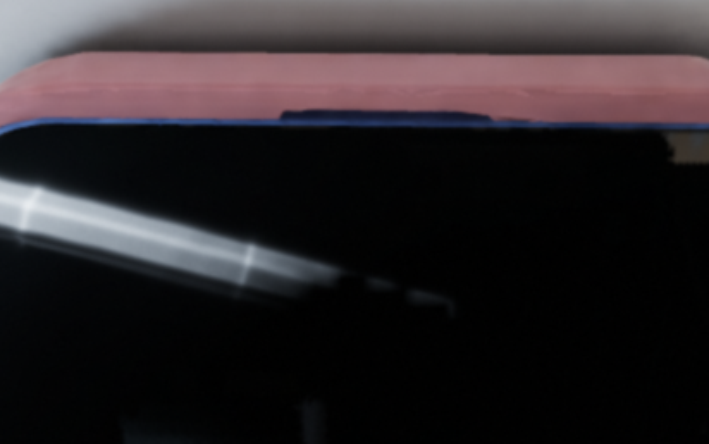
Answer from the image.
Along the camera's viewing axis, the surface at (353, 128) is 66 mm out.
The distance between the lens and the surface at (12, 427) is 78 mm.
The scene depth at the surface at (491, 286) is 72 mm.
The surface at (262, 277) has a depth from the camera of 72 mm.
The surface at (57, 52) sits 77 mm from the camera.
